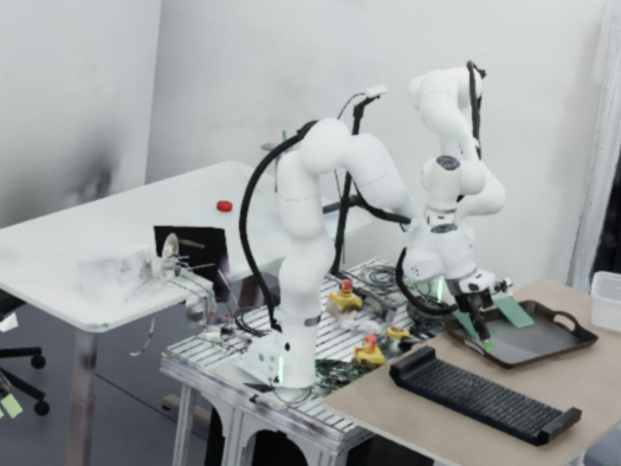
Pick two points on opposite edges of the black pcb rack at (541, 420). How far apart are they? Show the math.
Physical span ~ 49.3 cm
Opposite edges: (398, 360), (565, 431)
Span in the image = sqrt((565 - 398)**2 + (431 - 360)**2) = 181 px
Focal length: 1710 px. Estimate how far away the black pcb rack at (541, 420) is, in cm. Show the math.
Depth = focal length * physical span / span in the image = 1710 * 49.3 / 181 = 465.8 cm
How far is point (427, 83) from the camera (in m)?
4.926
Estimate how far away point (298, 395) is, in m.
4.581
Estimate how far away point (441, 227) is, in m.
4.378
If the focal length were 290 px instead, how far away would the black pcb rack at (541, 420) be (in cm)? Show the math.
Depth = focal length * physical span / span in the image = 290 * 49.3 / 181 = 79.0 cm
